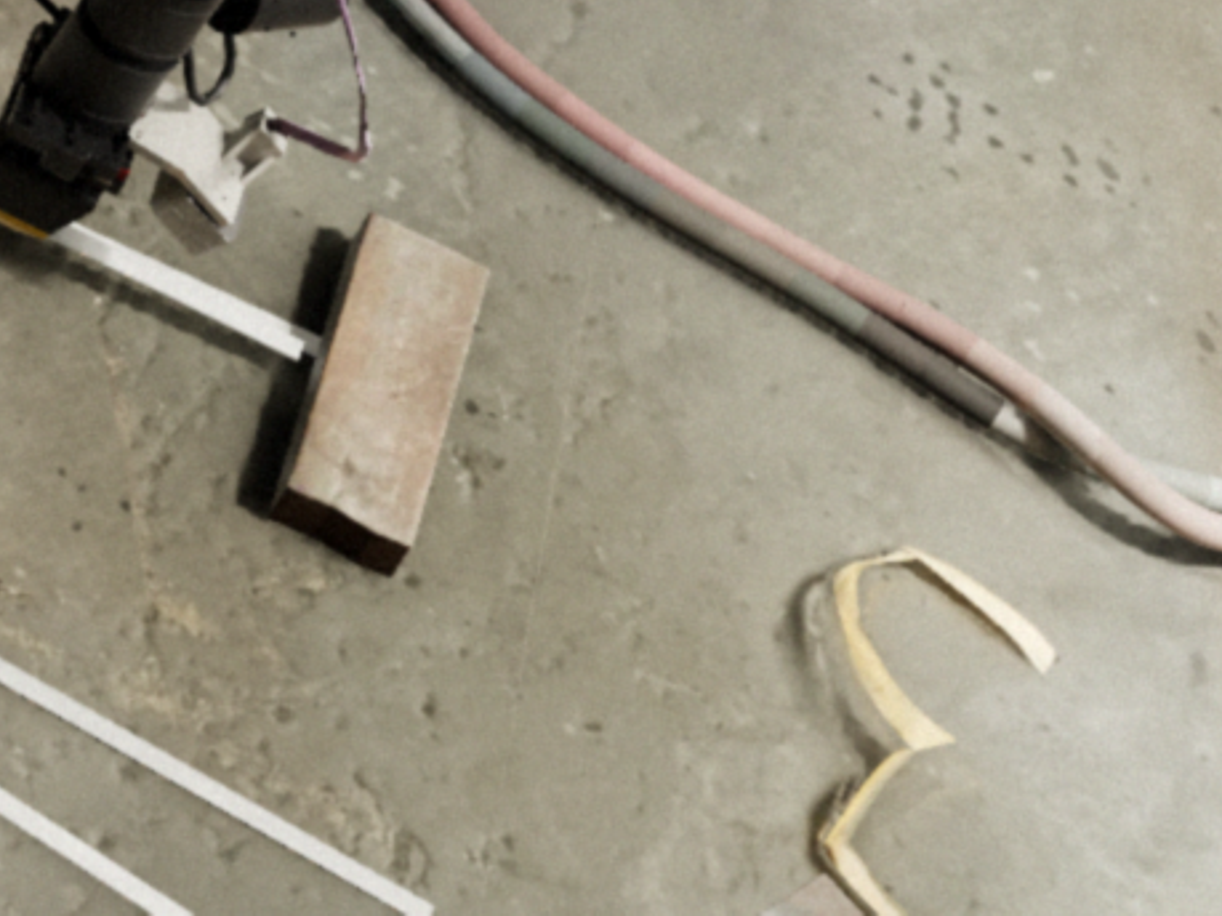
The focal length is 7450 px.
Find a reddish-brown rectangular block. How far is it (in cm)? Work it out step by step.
Location: (384, 280)
Edge pixels: (311, 374), (449, 415)
Size in pixels = √((449 - 311)² + (415 - 374)²) = 144 px
Real size ≈ 7.3 cm
Depth = focal length × real size / size in pixels = 7450 × 7.3 / 144 = 377.7 cm
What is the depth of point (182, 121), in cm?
369.7
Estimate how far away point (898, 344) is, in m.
3.981
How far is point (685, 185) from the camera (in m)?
3.992
